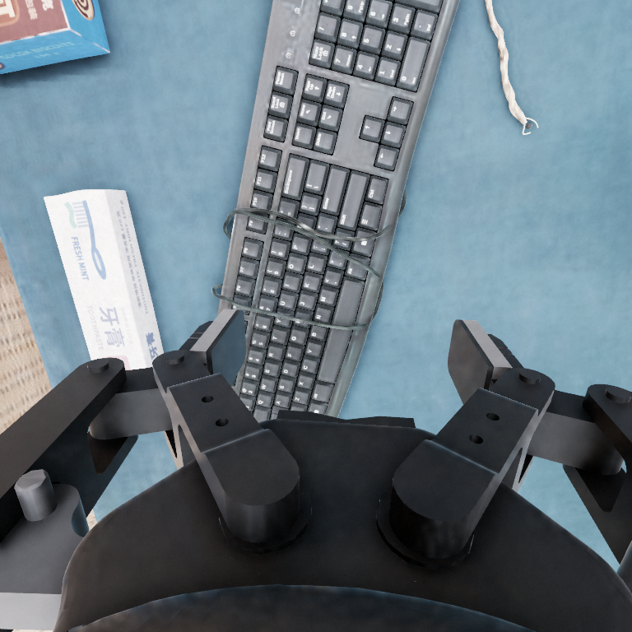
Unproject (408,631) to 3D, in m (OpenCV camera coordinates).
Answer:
(0.006, 0.020, 0.025)

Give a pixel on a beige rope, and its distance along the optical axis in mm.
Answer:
[495,29], 320 mm

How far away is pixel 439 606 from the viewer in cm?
2.8

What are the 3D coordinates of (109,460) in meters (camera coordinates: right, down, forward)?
(-0.053, 0.037, 0.099)

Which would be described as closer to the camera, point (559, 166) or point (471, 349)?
point (471, 349)

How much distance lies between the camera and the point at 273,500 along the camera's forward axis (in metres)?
0.056

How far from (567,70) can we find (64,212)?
18.10 inches

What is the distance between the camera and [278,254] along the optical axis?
0.371 m

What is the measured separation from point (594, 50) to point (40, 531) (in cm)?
45.7

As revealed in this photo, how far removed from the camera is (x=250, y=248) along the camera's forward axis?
37.1cm

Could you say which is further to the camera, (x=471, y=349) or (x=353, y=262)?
(x=353, y=262)

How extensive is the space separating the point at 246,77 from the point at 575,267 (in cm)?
35.4

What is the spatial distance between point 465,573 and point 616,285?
1.387 ft

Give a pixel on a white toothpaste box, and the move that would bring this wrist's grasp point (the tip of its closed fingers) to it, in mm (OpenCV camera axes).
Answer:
(81, 237), offset (-233, -81, 213)

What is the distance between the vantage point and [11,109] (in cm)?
37.5

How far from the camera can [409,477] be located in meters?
0.060

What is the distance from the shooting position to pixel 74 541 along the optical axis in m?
0.066

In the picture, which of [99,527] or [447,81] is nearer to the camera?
[99,527]

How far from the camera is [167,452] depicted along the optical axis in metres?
0.475
